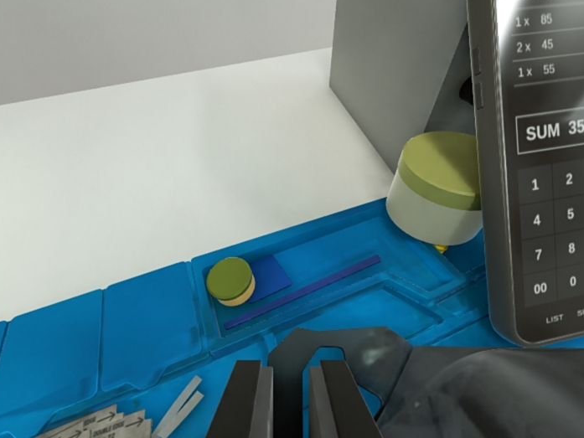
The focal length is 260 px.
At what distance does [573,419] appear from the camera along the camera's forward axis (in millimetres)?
65

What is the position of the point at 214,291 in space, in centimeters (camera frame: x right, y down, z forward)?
(-3.8, 3.5, 12.5)

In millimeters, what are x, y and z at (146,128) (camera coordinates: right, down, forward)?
(-147, -91, 263)

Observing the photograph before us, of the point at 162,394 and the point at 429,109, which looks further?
the point at 429,109

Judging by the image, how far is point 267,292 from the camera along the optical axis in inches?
5.43

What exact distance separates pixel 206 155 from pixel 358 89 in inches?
5.90

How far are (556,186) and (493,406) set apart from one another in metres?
0.091

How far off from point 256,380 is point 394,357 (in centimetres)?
4.6

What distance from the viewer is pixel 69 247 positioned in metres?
0.164

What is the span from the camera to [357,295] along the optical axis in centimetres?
13.3

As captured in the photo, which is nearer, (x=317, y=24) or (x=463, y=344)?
(x=463, y=344)

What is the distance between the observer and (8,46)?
810 millimetres

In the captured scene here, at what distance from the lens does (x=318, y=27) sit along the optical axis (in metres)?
1.146

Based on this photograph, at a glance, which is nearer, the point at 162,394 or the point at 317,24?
the point at 162,394

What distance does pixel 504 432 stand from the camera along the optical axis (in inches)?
2.63

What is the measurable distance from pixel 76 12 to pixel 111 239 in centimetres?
108.7

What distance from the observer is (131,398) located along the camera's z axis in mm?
108
